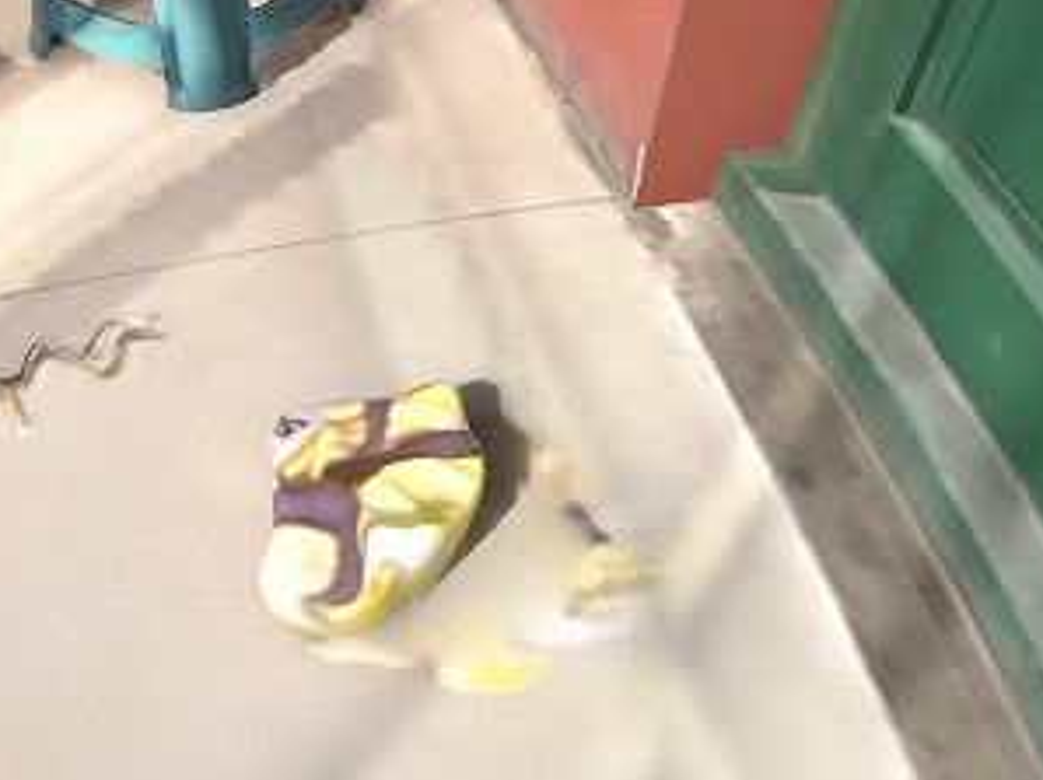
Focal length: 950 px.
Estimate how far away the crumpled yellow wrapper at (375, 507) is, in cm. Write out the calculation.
Real span ≈ 11.8 cm
Edge pixels: (273, 498), (472, 517)
Span in pixels = sqrt((472 - 273)^2 + (517 - 498)^2) = 200 px
Distance = focal length * real span / span in pixels = 950 * 11.8 / 200 = 56.0 cm
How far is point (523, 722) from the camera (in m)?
0.528
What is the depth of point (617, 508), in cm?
62.6
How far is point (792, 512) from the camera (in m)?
0.635
